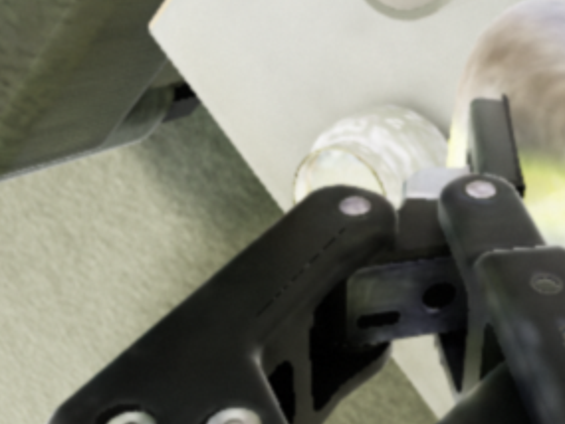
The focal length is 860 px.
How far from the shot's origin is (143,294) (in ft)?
4.54

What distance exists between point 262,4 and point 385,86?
0.09 metres

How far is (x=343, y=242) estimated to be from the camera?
11.3cm

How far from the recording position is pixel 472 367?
0.355 ft

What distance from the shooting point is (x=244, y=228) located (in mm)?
1208

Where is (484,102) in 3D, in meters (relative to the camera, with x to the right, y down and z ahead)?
(0.038, -0.021, 0.157)

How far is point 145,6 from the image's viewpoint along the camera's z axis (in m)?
0.71

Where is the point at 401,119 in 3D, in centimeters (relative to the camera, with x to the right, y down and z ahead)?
(6.3, -4.9, 44.5)

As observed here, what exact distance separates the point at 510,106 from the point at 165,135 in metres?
1.11

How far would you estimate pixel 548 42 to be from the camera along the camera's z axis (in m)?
0.17

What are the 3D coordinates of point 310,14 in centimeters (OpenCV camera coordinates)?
(1.7, -11.3, 49.0)

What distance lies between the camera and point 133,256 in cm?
137.2

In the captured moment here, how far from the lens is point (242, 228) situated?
3.970ft

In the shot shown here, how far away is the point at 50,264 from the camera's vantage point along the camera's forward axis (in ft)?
4.95
